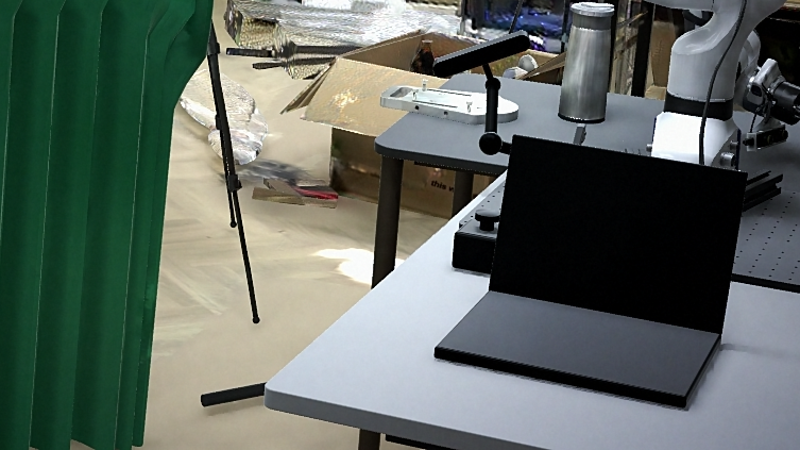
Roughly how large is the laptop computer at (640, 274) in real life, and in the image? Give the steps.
Real size ≈ 33.9 cm
Opposite edges: (495, 245), (728, 292)
Size in the image = √((728 - 495)² + (292 - 245)²) = 238 px
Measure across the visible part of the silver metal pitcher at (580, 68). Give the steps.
Real size ≈ 9.0 cm
Opposite edges: (564, 67), (608, 71)
Size in the image = √((608 - 564)² + (71 - 67)²) = 44 px
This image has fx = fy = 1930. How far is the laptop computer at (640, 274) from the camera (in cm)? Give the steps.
Distance = focal length × real size / size in the image = 1930 × 33.9 / 238 = 274.9 cm
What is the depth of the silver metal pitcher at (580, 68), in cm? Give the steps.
Distance = focal length × real size / size in the image = 1930 × 9.0 / 44 = 394.8 cm
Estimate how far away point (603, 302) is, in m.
2.730
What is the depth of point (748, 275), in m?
2.939
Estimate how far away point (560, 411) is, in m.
2.428
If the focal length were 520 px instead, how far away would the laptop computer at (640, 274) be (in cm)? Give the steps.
Distance = focal length × real size / size in the image = 520 × 33.9 / 238 = 74.1 cm
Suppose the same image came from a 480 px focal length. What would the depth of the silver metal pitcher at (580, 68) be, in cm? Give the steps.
Distance = focal length × real size / size in the image = 480 × 9.0 / 44 = 98.2 cm
